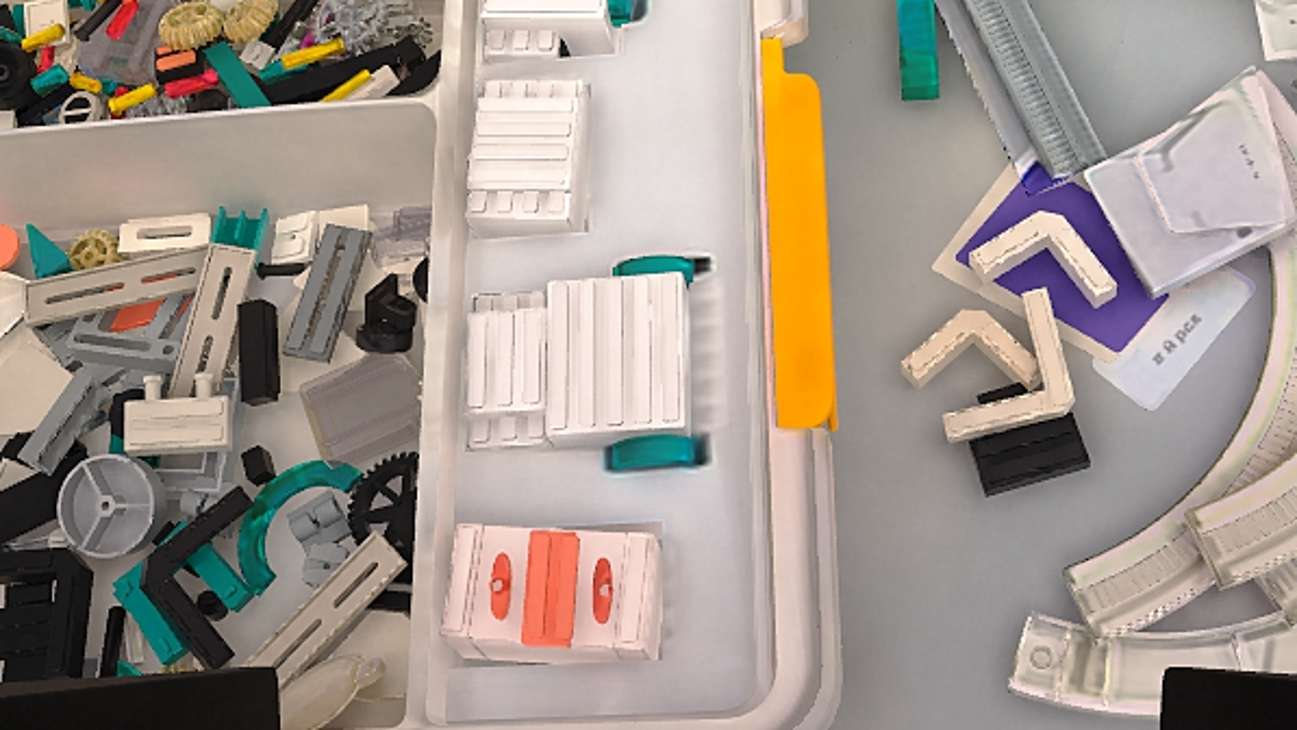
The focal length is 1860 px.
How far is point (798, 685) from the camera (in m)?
0.475
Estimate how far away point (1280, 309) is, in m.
0.576
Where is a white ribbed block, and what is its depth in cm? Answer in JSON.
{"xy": [520, 398], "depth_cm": 53.1}
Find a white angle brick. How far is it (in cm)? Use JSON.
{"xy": [935, 353], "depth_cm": 58.1}
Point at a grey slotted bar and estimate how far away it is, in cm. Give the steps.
Pixel: (300, 348)
Edges: (305, 358), (349, 228)
Size in the image = sqrt((349 - 305)**2 + (358 - 228)**2) = 137 px
Physical size ~ 4.8 cm
Depth = focal length * physical size / size in the image = 1860 * 4.8 / 137 = 65.2 cm
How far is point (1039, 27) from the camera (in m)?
0.634
